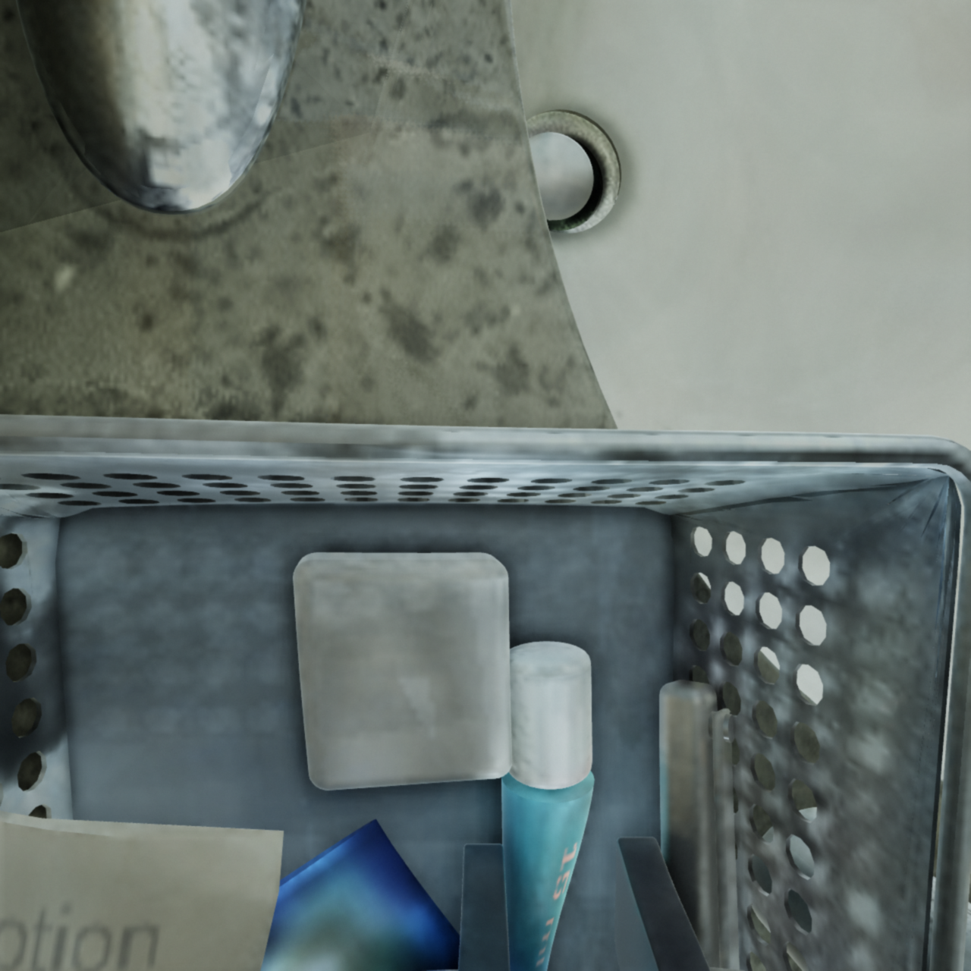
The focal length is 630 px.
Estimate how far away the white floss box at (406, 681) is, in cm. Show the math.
Physical span ≈ 4.2 cm
Edge pixels: (399, 553), (413, 784)
Apparent span = √((413 - 399)² + (784 - 553)²) = 231 px
Depth = focal length · physical span / apparent span = 630 · 4.2 / 231 = 11.5 cm
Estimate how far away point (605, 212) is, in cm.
28.8
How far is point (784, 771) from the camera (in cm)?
11.1
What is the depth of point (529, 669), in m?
0.114
